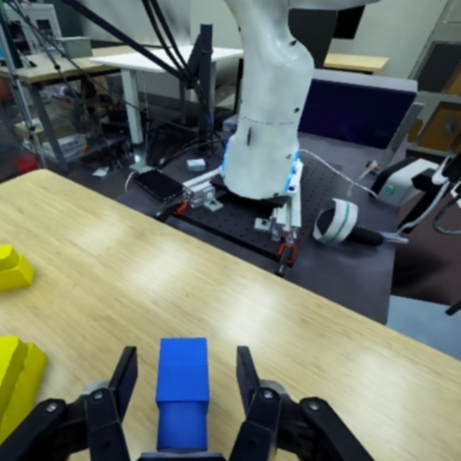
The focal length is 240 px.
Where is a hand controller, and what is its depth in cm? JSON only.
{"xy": [335, 222], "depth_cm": 43.6}
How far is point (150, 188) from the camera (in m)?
0.619
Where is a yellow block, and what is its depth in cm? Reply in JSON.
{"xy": [9, 271], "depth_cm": 32.4}
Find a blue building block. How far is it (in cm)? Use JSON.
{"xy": [196, 357], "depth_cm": 15.6}
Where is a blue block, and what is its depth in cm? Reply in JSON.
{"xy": [191, 435], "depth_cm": 12.9}
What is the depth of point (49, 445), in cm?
10.1
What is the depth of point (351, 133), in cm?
85.1
